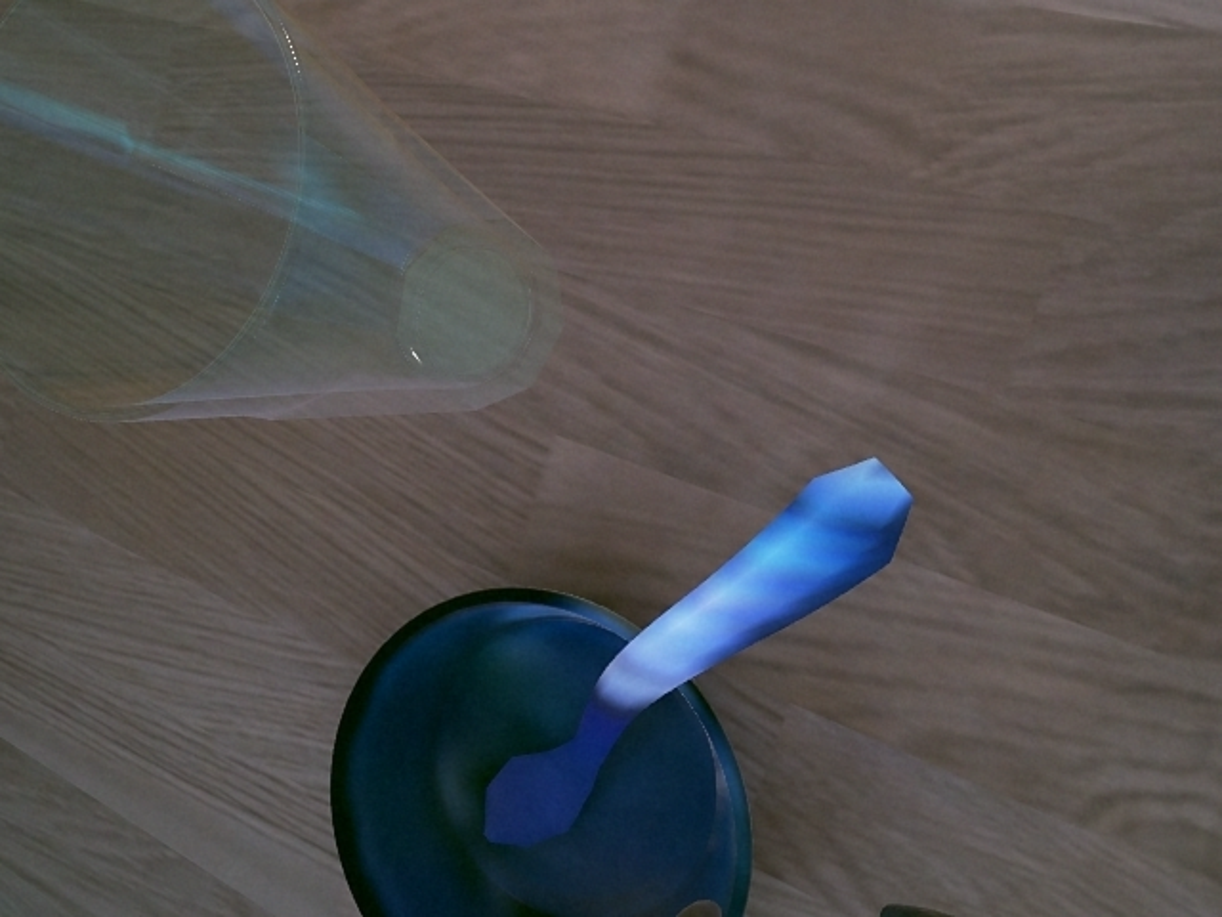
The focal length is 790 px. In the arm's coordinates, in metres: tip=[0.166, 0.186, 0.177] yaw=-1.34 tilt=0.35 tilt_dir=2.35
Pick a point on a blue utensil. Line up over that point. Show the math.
Blue utensil: pixel (781, 560)
Going straight down, the gripper lands at: (833, 746)
Gap right in the picture ≈ -0.007 m
Gap up in the picture ≈ 0.061 m
Picture right, in the arm's axes = (cos(yaw), sin(yaw)) = (cos(-1.34), sin(-1.34)) = (0.229, -0.973)
Picture up, in the arm's axes = (-sin(yaw), cos(yaw)) = (0.973, 0.229)
Move = gap right × picture right + gap up × picture up = -0.007 × (0.229, -0.973) + 0.061 × (0.973, 0.229) = (0.058, 0.021) m
Target = tip + move = (0.166, 0.186) + (0.058, 0.021) = (0.224, 0.207) m
Length of the move = √(0.058² + 0.021²) = 0.062 m
Lined up to begin with (within 0.02 m)? 0.062 ≥ 0.02, so no
